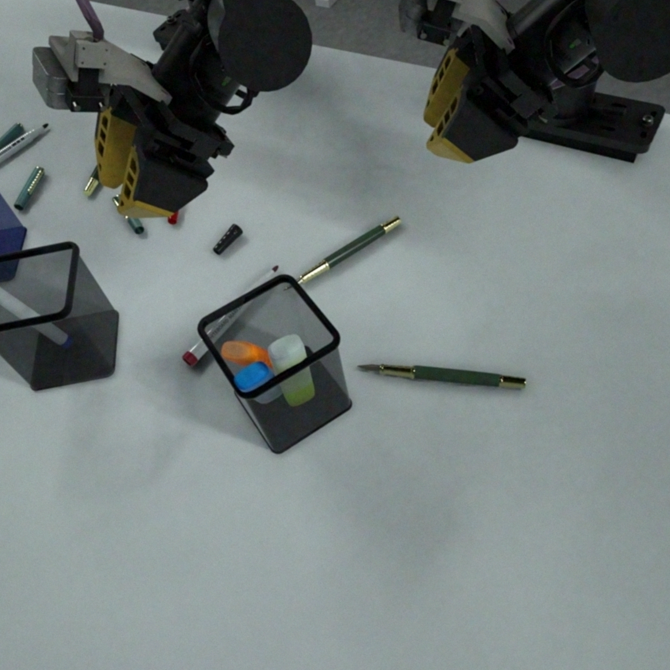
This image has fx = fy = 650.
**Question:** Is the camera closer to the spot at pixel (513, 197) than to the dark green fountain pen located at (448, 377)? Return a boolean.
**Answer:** False

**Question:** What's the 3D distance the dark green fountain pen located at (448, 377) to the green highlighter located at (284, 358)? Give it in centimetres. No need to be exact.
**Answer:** 16 centimeters

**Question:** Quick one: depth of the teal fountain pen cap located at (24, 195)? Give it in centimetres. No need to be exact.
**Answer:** 74 centimeters

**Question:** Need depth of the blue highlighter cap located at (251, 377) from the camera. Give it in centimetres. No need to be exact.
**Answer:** 43 centimeters

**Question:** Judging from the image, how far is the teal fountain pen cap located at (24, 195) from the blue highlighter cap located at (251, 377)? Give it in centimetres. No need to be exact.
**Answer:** 47 centimeters

